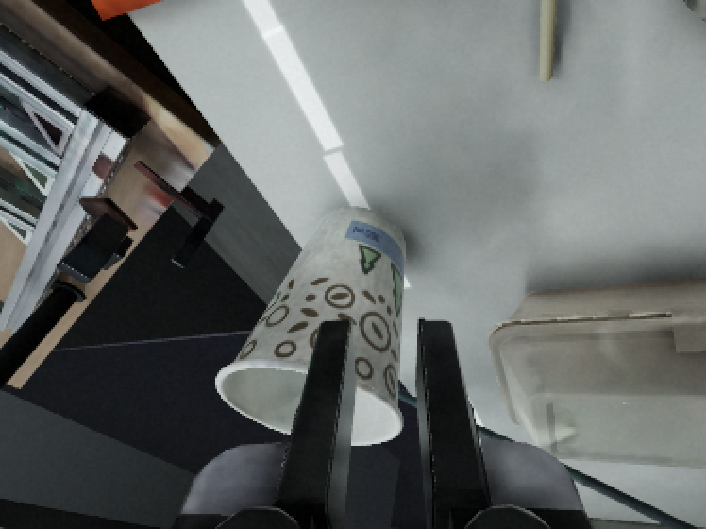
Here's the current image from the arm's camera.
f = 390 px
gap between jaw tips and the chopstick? 0.133 m away.
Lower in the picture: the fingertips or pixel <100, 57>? The fingertips are lower in the picture.
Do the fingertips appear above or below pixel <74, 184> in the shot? In the shot, the fingertips are below pixel <74, 184>.
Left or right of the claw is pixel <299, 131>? Left, judging by the image.
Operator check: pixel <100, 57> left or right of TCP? For pixel <100, 57>, it's left.
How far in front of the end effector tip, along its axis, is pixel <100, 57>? Still 0.310 m.
